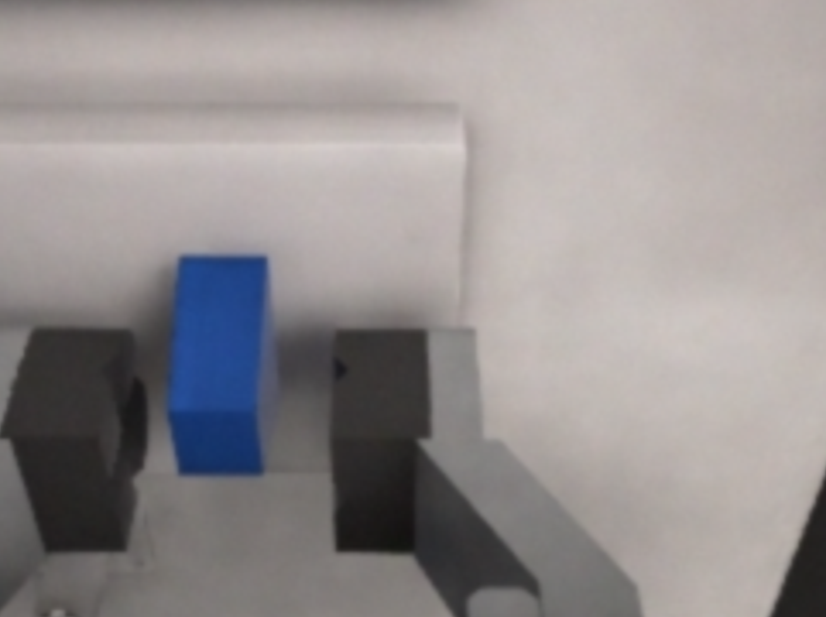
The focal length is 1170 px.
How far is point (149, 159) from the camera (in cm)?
11.3
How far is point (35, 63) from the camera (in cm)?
11.5
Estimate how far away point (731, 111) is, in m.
0.119
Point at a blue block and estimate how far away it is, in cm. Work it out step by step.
Location: (210, 337)
Endpoints: (224, 257), (224, 476)
Size in the image = 476 - 257 = 219 px
Actual size ≈ 2.2 cm
Distance = focal length × actual size / size in the image = 1170 × 2.2 / 219 = 11.8 cm
